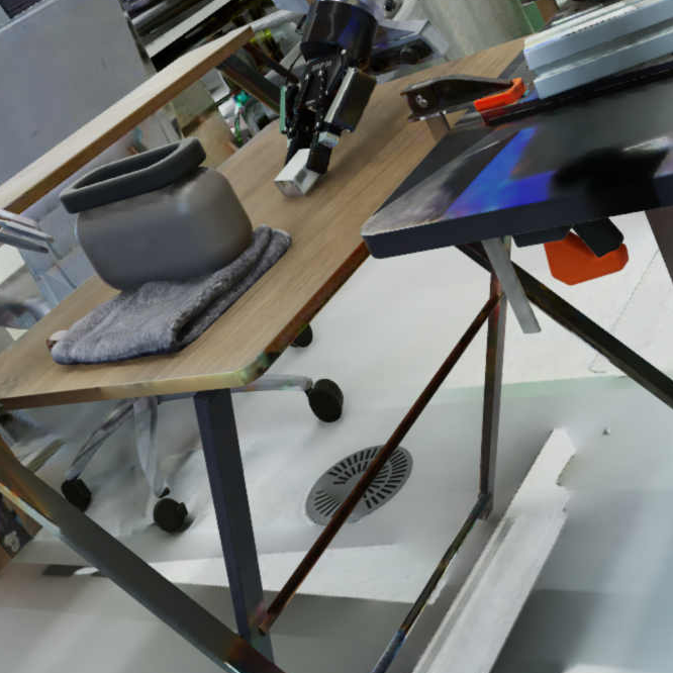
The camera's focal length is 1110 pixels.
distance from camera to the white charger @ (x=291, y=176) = 1.11 metres
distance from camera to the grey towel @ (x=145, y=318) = 0.97 metres
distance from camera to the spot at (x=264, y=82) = 1.51 metres
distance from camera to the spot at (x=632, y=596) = 1.46 metres
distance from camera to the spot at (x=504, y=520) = 1.72 metres
